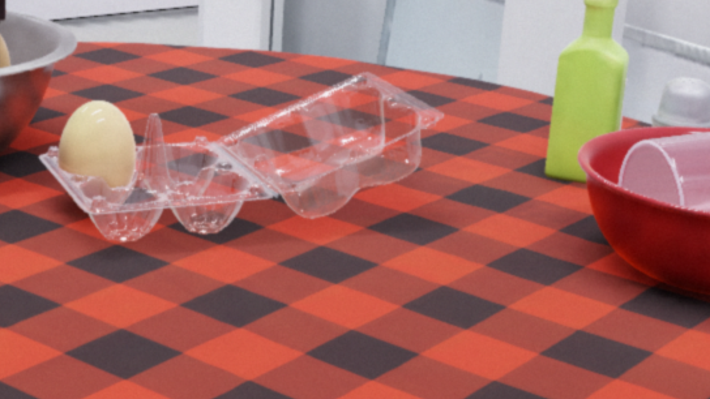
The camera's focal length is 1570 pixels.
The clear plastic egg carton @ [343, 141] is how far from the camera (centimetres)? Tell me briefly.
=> Estimated at 97.7 cm.
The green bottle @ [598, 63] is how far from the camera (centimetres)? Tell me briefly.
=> Estimated at 98.4 cm.
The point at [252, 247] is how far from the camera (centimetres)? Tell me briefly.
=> Estimated at 86.4 cm.
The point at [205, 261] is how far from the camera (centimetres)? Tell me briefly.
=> Estimated at 83.8 cm.
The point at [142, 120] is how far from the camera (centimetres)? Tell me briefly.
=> Estimated at 108.1 cm.
